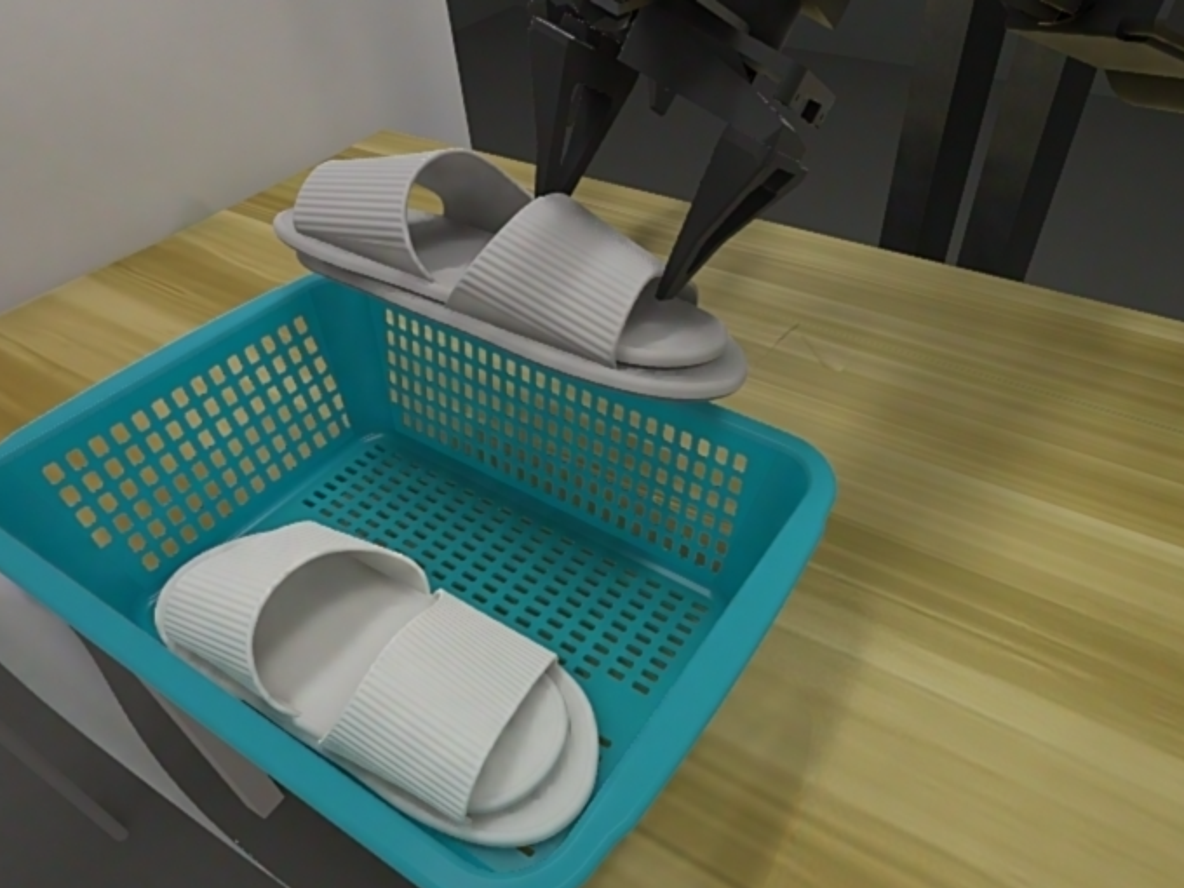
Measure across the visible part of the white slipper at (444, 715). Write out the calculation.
True span ≈ 9.2 cm
Endpoints: (386, 800), (507, 627)
Span in pixels = √((507 − 386)² + (800 − 627)²) = 211 px
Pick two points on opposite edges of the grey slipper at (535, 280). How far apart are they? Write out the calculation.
True span ≈ 7.6 cm
Endpoints: (506, 351), (570, 196)
Span in pixels = √((570 − 506)² + (351 − 196)²) = 168 px
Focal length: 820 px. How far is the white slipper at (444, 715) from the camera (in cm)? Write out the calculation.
Depth = focal length × true span / span in pixels = 820 × 9.2 / 211 = 35.8 cm
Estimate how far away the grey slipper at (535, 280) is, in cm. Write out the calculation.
Depth = focal length × true span / span in pixels = 820 × 7.6 / 168 = 37.1 cm
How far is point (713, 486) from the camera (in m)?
0.421
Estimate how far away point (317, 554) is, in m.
0.378
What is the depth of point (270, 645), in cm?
40.5
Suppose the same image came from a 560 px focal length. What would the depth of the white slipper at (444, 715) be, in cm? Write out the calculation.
Depth = focal length × true span / span in pixels = 560 × 9.2 / 211 = 24.4 cm
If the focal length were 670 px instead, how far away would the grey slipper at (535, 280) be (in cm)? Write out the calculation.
Depth = focal length × true span / span in pixels = 670 × 7.6 / 168 = 30.3 cm
